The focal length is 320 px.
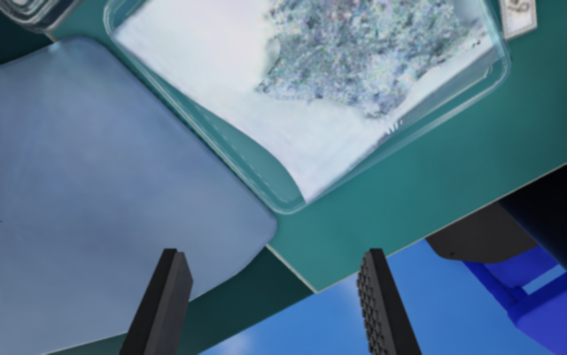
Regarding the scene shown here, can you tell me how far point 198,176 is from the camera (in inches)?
10.47

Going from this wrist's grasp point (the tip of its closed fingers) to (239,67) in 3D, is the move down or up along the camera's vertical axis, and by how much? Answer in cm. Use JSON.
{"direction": "up", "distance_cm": 10.5}

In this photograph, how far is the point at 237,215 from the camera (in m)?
0.285

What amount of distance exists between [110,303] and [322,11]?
34.0 cm

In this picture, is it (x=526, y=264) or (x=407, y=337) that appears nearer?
(x=407, y=337)

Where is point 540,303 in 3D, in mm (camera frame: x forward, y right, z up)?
(780, 622, -303)

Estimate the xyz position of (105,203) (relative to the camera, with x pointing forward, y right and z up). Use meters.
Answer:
(0.277, -0.152, -0.022)

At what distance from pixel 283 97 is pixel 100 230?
204mm

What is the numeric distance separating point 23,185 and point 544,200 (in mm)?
648

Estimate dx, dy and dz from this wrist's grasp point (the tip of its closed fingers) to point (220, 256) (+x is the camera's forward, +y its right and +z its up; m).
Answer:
(0.175, -0.057, -0.046)

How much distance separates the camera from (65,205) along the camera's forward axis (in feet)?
0.911

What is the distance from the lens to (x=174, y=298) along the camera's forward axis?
0.109m

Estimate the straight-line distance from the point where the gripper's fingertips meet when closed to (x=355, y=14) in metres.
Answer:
0.157

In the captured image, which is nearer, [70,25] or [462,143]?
[70,25]

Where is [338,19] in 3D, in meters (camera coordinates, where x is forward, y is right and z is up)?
(0.205, 0.035, 0.100)

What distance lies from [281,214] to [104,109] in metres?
0.163

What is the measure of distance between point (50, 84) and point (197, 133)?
0.105 meters

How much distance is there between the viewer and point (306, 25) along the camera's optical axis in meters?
0.208

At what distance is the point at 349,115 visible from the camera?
241 mm

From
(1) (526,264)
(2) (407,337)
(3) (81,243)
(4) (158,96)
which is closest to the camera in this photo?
(2) (407,337)

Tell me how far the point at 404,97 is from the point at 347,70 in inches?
1.78

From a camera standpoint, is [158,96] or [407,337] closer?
[407,337]

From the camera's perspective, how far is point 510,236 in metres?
0.748

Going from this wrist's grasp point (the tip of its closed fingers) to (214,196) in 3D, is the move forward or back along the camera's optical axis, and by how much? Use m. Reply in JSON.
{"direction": "forward", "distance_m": 0.141}

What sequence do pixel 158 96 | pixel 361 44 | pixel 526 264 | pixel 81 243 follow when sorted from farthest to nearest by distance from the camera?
pixel 526 264 → pixel 81 243 → pixel 158 96 → pixel 361 44

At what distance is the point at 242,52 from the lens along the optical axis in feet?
0.723

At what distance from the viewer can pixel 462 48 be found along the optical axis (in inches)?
8.22
